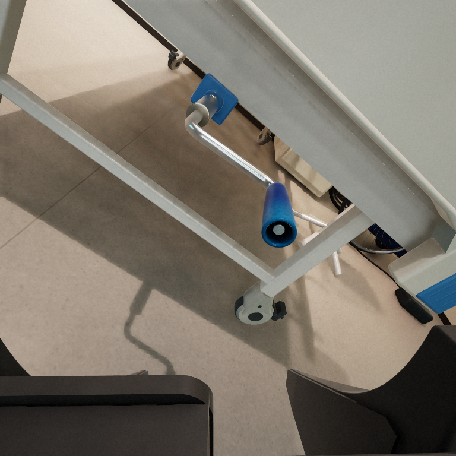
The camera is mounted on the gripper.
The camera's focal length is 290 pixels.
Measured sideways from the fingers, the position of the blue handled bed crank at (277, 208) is 1.7 inches to the right.
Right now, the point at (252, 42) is 14.3 inches from the gripper tips.
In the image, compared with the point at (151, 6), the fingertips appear lower.
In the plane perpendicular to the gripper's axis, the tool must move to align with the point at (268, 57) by 2.5 inches to the right and 7.5 inches up.
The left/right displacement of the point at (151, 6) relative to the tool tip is 3.1 inches to the left.
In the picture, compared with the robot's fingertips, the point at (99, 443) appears lower.
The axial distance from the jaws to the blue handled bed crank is 3.4 inches.
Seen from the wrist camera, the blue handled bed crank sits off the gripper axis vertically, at 2.5 inches up.
